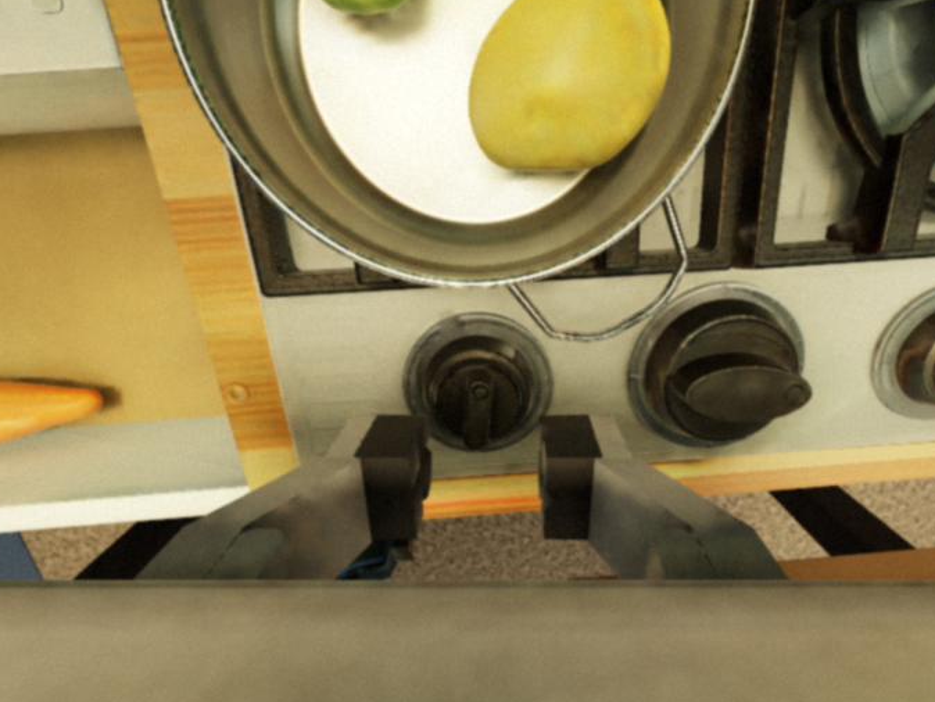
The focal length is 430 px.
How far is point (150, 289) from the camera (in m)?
0.22
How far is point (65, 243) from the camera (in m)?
0.21
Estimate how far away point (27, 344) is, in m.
0.23
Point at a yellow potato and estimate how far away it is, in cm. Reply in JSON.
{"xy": [558, 82], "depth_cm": 7.6}
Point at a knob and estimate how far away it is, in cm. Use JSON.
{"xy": [459, 401], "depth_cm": 13.0}
